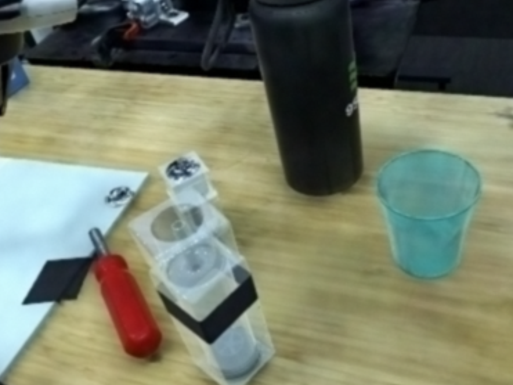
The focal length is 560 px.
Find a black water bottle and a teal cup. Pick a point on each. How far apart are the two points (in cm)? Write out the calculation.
Black water bottle: at (322, 132), depth ≈ 49.3 cm
Teal cup: at (427, 202), depth ≈ 47.9 cm
Gap in the image plane ≈ 10.8 cm
Depth gap = 49.3 − 47.9 = 1.4 cm
Distance = √(gap in the image plane² + depth gap²) = √(10.8² + 1.4²) = 10.9 cm
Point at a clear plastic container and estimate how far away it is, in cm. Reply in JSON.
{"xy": [212, 266], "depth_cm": 33.0}
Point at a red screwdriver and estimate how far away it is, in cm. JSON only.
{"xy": [132, 326], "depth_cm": 42.7}
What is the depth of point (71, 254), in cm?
52.7
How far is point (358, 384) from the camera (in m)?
0.401
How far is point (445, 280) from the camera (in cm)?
45.7
